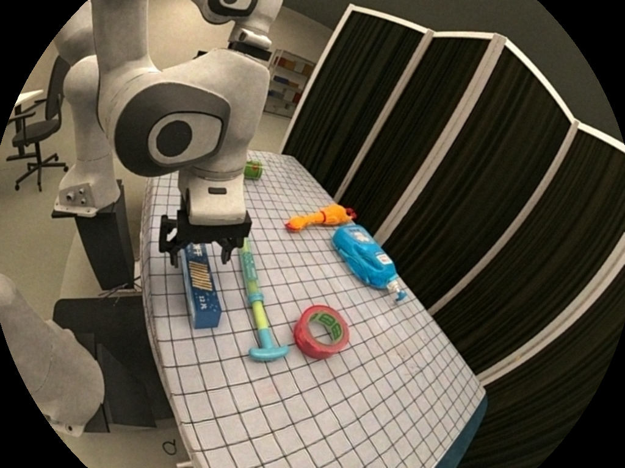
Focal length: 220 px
Query: Give the depth of the blue bottle near 362,264 relative to the camera.
Options: 14.1 cm | 60.9 cm | 29.3 cm | 126.5 cm
Result: 60.9 cm
Query: Is it the blue box near 201,273 or point 187,144 that's closer to the camera?
Options: point 187,144 | the blue box near 201,273
Result: point 187,144
Query: Pick the nearer of the red tape roll near 319,311 and the orange rubber chicken near 335,212.
Options: the orange rubber chicken | the red tape roll
Result: the red tape roll
Query: am i right that point 390,267 is further from camera than point 114,102
Options: Yes | No
Result: Yes
